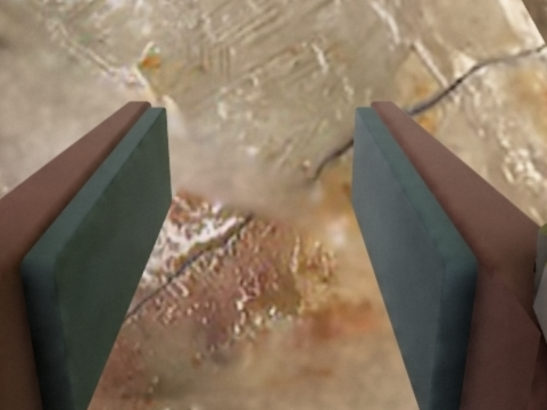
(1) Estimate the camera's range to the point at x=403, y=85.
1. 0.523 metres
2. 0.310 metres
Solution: 2.
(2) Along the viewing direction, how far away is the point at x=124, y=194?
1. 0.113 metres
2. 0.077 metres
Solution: 2.
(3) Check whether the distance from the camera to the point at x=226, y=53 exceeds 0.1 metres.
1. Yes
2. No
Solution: 1.
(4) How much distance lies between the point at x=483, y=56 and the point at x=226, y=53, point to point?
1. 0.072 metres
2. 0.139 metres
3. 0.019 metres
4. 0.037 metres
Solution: 2.
